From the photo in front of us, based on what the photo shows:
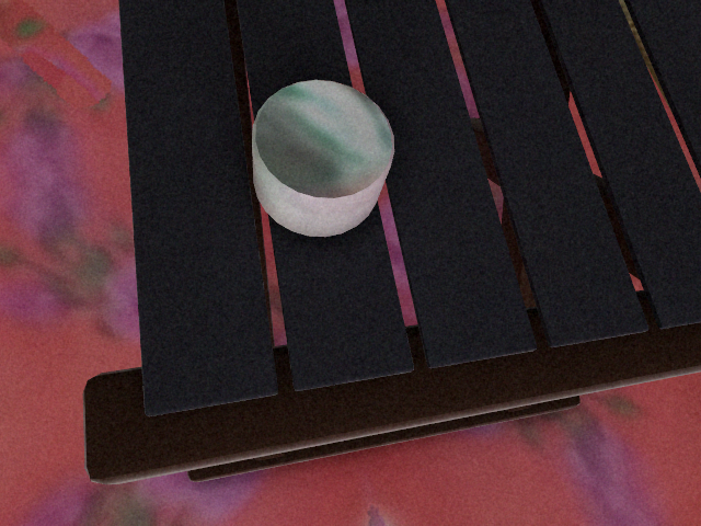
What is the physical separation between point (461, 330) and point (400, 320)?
19 mm

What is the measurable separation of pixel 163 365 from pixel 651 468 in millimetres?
393

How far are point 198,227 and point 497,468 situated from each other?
311 millimetres

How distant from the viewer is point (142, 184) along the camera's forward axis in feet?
0.580

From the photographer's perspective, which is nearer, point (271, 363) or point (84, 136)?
point (271, 363)

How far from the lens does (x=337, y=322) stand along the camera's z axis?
170 millimetres

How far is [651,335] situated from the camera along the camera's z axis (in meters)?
0.185

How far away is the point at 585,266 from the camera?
0.618 feet

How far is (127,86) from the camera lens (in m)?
0.188

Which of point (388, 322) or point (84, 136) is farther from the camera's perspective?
point (84, 136)

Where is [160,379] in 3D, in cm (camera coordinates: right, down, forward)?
(-5.2, 3.2, 15.7)

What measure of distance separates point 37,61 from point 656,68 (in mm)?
450

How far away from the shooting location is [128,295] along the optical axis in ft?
1.333

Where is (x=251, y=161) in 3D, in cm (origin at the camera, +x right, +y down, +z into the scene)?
(-4.8, -4.9, 27.9)

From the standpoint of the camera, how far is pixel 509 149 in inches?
7.91

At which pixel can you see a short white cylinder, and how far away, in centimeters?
(306,144), 16.0 centimeters

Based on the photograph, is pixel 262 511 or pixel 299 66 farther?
pixel 262 511

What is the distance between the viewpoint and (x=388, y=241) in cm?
44.9
